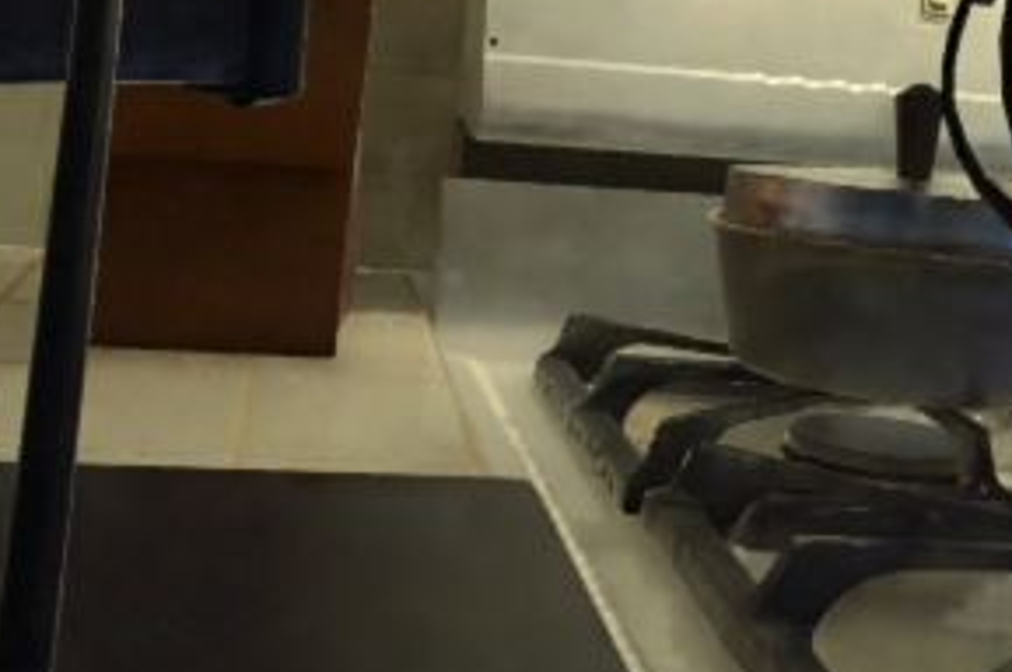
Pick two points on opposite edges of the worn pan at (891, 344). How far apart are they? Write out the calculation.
Real size ~ 5.6 cm
Opposite edges: (878, 398), (900, 252)
Size in pixels = sqrt((900 - 878)**2 + (398 - 252)**2) = 148 px
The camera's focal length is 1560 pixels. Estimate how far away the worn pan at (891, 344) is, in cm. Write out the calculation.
Distance from the camera = focal length * real size / size in pixels = 1560 * 5.6 / 148 = 59.0 cm
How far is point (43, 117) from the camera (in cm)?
82.6
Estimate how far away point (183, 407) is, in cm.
55.7
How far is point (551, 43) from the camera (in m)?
0.742
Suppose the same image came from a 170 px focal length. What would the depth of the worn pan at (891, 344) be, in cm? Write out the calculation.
Distance from the camera = focal length * real size / size in pixels = 170 * 5.6 / 148 = 6.4 cm
